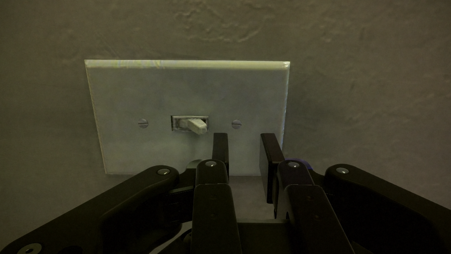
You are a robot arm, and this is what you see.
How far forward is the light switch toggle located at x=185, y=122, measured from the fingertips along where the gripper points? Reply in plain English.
Only counting the approach direction, the light switch toggle located at x=185, y=122 is forward of the fingertip plane by 2.4cm.
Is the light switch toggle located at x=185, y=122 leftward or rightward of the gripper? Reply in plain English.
To line up with the light switch toggle located at x=185, y=122, the gripper must shift left.
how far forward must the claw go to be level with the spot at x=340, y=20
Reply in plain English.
The approach-axis offset between the TCP and the spot at x=340, y=20 is 2.4cm.
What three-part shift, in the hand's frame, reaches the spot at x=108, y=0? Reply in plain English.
Using the gripper's own axes, the move from the fingertips to the spot at x=108, y=0 is 7.7cm to the left, 8.1cm up and 2.5cm forward.
